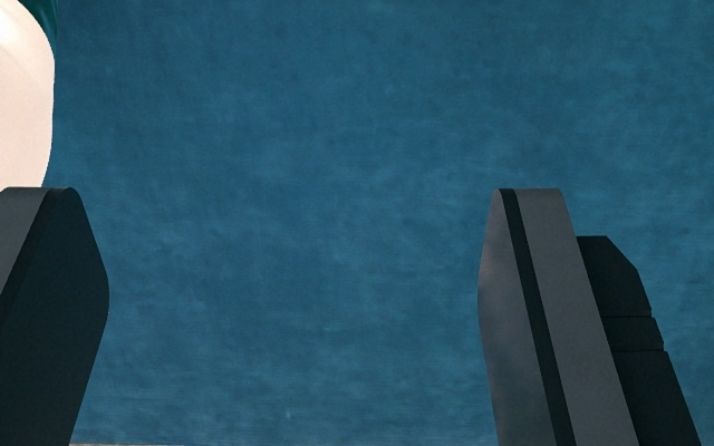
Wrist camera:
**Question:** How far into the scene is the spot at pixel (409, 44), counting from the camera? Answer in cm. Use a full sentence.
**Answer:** The estimated depth of the spot at pixel (409, 44) from the camera is 40.2 centimetres.

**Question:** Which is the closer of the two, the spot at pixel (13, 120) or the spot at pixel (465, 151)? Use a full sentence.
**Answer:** Checking the spot at pixel (13, 120) against the spot at pixel (465, 151), the one with less depth is the spot at pixel (13, 120).

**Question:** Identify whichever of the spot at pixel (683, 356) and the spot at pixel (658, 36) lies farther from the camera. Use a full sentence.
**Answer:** Of the spot at pixel (683, 356) and the spot at pixel (658, 36), the one sitting further away is the spot at pixel (683, 356).

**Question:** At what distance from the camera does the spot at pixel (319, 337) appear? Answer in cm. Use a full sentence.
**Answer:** The z-distance from the camera to the spot at pixel (319, 337) is 57.9 centimetres.

